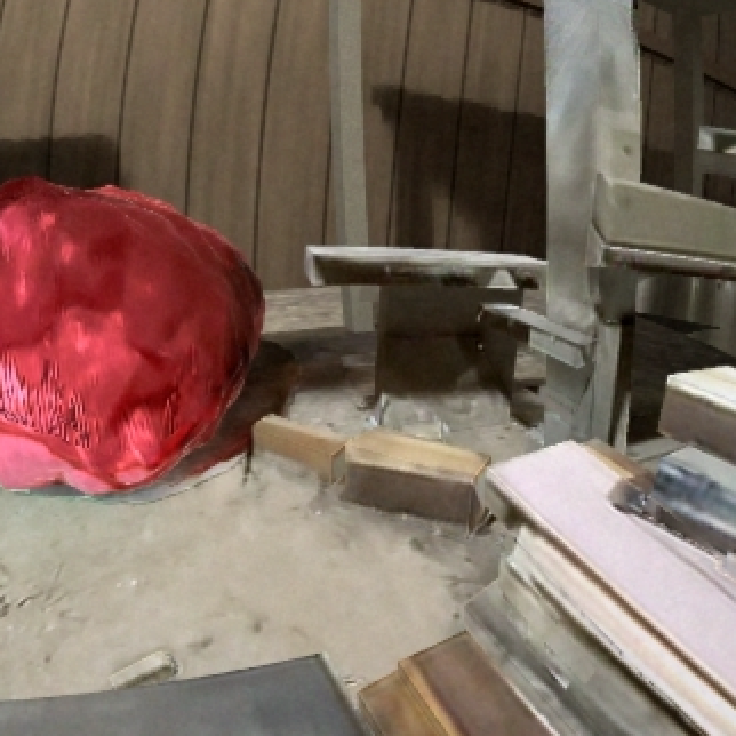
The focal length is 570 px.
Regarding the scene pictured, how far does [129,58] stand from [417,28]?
71.4 cm

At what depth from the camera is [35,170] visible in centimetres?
112.3

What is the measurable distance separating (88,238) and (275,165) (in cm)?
100.4

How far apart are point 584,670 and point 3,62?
151.1 centimetres

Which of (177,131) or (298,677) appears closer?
(298,677)

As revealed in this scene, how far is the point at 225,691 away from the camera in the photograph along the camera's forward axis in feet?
0.580

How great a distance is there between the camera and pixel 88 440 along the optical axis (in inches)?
14.90

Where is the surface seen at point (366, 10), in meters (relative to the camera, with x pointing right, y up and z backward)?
(-0.042, 0.897, -1.245)

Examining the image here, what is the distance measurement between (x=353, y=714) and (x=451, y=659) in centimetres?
4.0

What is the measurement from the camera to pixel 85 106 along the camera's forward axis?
1.120 meters

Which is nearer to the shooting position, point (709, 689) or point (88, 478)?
point (709, 689)

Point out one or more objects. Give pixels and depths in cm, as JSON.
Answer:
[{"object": "short tan bar", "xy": [330, 456], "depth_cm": 43.9}, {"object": "red bag", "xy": [122, 380], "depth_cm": 38.6}, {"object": "short wooden bar", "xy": [456, 494], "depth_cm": 36.2}]

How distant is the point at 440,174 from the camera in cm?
143.4

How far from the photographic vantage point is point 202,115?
121.4cm

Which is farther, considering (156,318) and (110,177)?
(110,177)

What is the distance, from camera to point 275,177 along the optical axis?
4.302 feet

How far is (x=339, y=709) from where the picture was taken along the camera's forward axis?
17.1cm

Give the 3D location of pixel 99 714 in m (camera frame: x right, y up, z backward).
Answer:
(-0.100, -0.116, -0.159)
